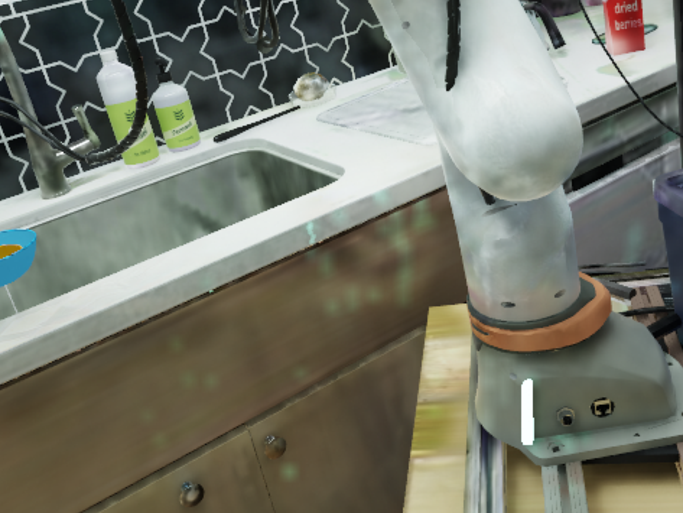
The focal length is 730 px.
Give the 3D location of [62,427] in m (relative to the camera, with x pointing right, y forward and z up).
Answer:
(-0.328, 0.889, -0.199)

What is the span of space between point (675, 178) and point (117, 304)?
636mm

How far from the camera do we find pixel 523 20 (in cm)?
57.6

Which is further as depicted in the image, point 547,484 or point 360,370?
point 360,370

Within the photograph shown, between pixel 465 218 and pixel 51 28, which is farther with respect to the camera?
pixel 51 28

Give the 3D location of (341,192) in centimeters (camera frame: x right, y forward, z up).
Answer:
(0.0, 103.3, 9.0)

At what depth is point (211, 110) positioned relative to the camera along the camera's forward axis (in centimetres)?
152.6

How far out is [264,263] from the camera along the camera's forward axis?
37.44 inches

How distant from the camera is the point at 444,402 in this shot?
0.909 m

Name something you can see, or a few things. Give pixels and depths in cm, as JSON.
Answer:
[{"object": "red packet", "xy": [625, 39], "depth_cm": 137.7}]

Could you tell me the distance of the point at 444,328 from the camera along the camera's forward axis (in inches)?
41.49

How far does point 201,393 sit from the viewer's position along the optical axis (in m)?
0.973

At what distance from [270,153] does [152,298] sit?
54.5 centimetres

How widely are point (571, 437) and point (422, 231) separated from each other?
42.8cm

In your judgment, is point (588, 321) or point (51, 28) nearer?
point (588, 321)

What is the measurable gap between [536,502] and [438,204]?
47.7 cm

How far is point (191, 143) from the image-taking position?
1412 mm

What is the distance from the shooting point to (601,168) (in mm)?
1262
